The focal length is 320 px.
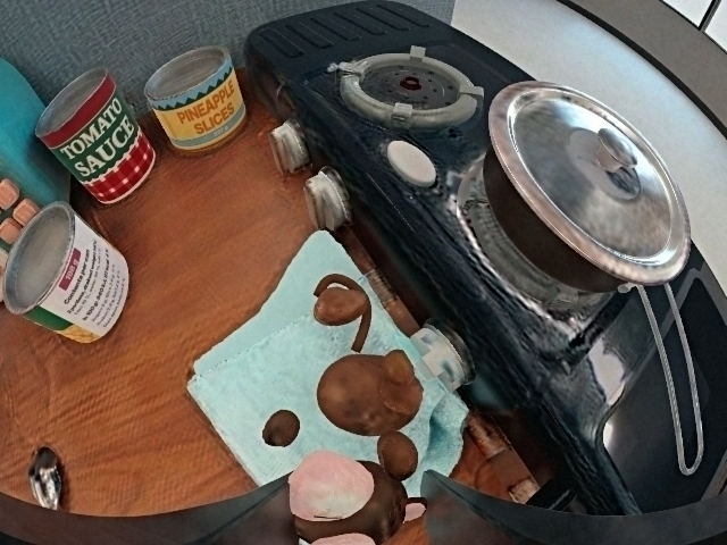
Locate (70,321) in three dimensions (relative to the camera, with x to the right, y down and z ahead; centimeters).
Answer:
(-15.4, 2.6, 12.0)

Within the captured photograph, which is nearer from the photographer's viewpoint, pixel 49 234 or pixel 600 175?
pixel 600 175

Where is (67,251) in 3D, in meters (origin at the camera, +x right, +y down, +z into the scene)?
(-0.140, -0.010, 0.108)

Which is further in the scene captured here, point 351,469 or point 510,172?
point 510,172

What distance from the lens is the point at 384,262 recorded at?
15.1cm

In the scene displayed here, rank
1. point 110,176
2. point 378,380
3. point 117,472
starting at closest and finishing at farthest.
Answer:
point 378,380 < point 117,472 < point 110,176

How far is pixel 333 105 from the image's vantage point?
0.538 feet

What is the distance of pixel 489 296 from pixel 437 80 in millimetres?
143

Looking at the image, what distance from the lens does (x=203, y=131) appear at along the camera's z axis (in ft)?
0.625

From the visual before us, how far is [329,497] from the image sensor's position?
0.061m

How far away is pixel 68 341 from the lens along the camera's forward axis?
0.143 meters

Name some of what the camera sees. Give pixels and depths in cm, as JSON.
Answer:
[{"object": "saucepan", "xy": [503, 202], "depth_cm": 10.5}, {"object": "silver metal pot lid", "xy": [590, 186], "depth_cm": 9.0}, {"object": "stove knob", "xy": [433, 359], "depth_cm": 11.6}, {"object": "yellow pineapple can", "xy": [186, 99], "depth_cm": 16.3}, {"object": "toy", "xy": [379, 393], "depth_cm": 8.5}, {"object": "tomato sauce can", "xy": [78, 128], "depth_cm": 12.7}]

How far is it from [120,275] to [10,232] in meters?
0.103

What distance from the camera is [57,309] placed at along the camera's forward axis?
0.356 feet

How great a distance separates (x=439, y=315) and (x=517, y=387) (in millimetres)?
42

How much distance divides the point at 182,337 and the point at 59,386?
0.105 m

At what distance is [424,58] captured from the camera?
6.97 inches

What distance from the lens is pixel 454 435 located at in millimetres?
124
